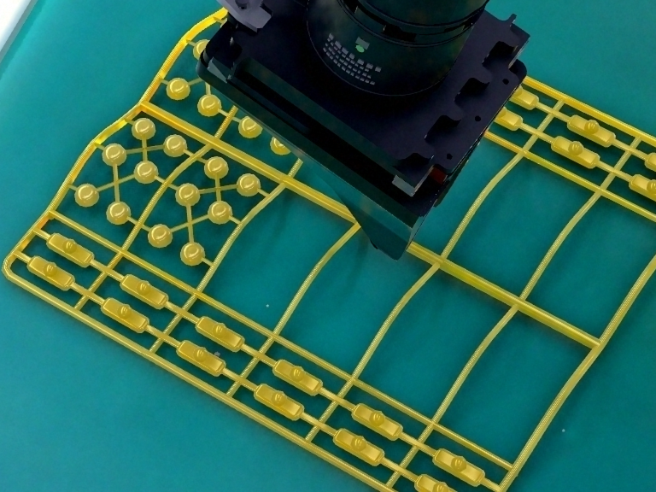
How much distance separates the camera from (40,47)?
1033 millimetres

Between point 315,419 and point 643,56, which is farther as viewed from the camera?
point 643,56

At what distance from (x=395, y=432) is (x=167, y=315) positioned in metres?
0.107

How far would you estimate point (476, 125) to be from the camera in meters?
0.873

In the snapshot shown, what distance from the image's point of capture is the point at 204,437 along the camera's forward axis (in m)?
0.926

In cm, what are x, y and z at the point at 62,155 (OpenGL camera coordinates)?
(-11.1, 3.8, -100.1)

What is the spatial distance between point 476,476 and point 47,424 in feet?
0.549

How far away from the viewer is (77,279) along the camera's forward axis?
967 mm

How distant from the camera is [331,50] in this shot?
0.842 m

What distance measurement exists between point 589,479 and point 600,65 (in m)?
0.200

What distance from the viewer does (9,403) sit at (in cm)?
93.5

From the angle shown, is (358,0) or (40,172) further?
(40,172)

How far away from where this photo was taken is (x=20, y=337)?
3.123ft

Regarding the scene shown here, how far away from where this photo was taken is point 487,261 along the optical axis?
0.969 m

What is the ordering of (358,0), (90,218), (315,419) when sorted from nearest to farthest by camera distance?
(358,0), (315,419), (90,218)

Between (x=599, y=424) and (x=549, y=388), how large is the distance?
0.025 metres

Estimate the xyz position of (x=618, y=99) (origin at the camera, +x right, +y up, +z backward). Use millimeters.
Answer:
(123, 62, -1013)
